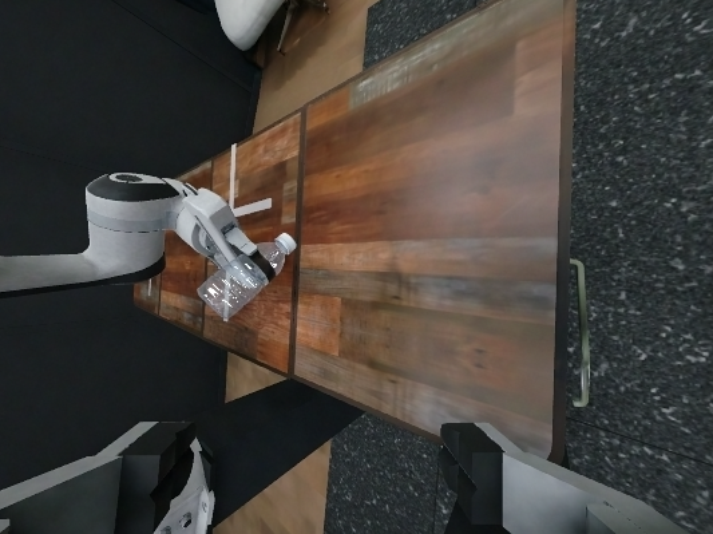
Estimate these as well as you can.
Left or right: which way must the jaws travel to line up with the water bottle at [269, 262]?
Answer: Left.
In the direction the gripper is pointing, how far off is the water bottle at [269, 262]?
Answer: 29.3 centimetres.
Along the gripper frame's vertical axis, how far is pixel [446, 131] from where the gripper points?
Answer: 26.8 centimetres up.
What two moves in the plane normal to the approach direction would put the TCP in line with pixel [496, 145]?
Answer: 21.9 centimetres right, then 22.6 centimetres up.
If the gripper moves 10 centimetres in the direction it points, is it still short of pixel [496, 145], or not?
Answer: Yes.
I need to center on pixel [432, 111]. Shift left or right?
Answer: Right.
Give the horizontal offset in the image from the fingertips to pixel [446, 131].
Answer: 17.4 centimetres right.
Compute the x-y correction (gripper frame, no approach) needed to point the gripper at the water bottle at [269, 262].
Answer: 8.0 centimetres left, then 8.2 centimetres up.
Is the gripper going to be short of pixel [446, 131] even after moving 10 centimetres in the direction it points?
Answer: Yes.
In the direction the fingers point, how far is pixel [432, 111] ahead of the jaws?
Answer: 25.5 centimetres.
